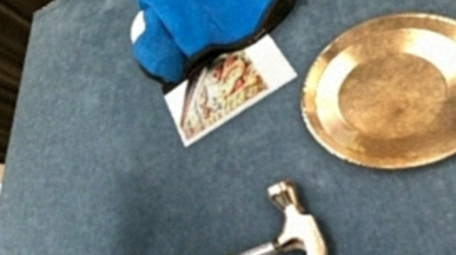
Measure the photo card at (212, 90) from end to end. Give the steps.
Physical size ≈ 14.3 cm
Endpoints: (172, 116), (278, 48)
Apparent size = √((278 - 172)² + (116 - 48)²) = 126 px
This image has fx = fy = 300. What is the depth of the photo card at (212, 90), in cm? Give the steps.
Depth = focal length × physical size / apparent size = 300 × 14.3 / 126 = 34.0 cm
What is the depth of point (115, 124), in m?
0.423
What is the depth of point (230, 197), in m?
0.311
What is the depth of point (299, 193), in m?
0.279
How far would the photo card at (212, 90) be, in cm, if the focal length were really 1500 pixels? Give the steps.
Depth = focal length × physical size / apparent size = 1500 × 14.3 / 126 = 170.2 cm
